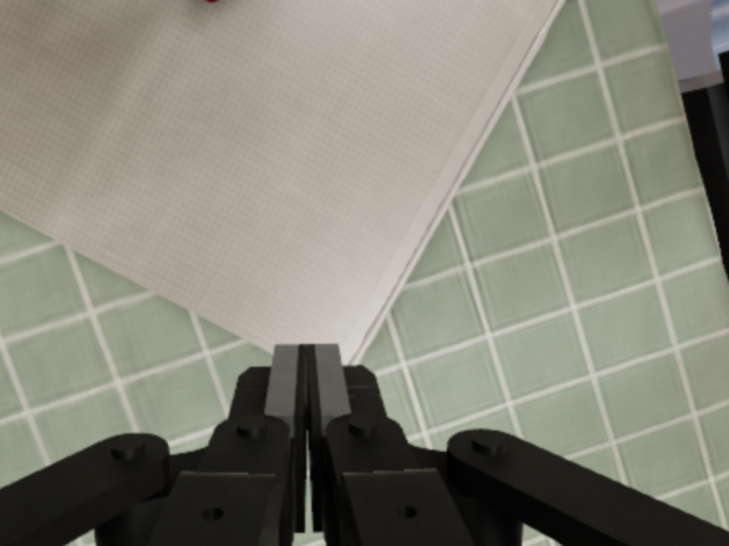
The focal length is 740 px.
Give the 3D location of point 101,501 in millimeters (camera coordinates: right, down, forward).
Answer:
(-35, 30, 97)

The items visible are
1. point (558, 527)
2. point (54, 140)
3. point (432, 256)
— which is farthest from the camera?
point (432, 256)

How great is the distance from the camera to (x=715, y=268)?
0.408 metres

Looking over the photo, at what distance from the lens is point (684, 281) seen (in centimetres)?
40.6

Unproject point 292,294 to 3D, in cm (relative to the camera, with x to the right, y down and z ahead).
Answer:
(-3.7, 1.1, 37.2)

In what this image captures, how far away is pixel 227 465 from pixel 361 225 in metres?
0.274

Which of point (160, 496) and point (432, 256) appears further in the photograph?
point (432, 256)

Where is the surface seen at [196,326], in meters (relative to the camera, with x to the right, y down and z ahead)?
(-0.085, 0.027, 0.368)

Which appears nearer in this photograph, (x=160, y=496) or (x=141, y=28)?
(x=160, y=496)

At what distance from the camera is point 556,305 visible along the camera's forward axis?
0.397m

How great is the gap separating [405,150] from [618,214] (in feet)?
0.390

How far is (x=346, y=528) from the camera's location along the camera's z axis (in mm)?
92

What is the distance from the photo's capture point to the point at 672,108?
394 mm

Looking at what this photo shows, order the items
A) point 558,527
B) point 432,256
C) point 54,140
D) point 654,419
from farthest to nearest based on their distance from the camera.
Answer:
point 654,419, point 432,256, point 54,140, point 558,527

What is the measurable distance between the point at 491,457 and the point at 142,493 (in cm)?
5.0

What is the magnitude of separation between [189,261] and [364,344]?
98 mm

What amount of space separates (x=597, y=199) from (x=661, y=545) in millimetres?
324

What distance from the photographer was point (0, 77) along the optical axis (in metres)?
0.337

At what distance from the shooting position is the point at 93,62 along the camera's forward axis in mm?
343

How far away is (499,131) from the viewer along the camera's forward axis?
38.1cm

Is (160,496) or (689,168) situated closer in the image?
(160,496)

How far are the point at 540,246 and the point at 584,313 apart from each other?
1.71 inches

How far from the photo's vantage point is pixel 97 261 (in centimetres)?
35.5
